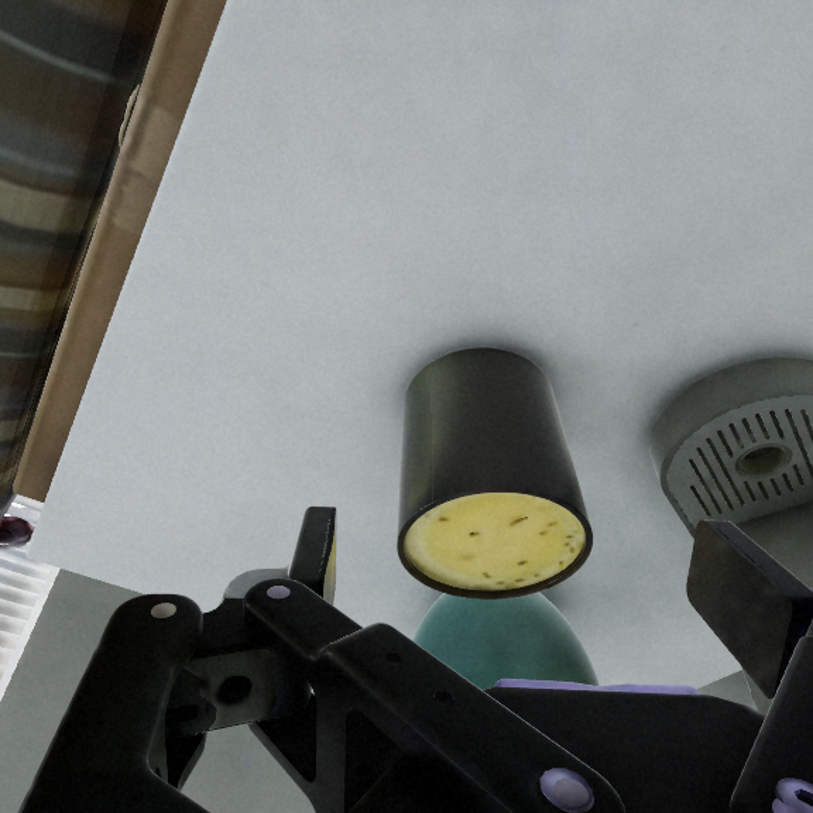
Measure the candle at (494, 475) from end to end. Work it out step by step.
Actual size: about 12.9 cm
Endpoints: (494, 347), (494, 599)
Size in pixels = 599 - 347 = 252 px
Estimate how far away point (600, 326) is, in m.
0.34
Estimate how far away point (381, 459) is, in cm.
41.3
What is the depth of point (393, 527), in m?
0.46
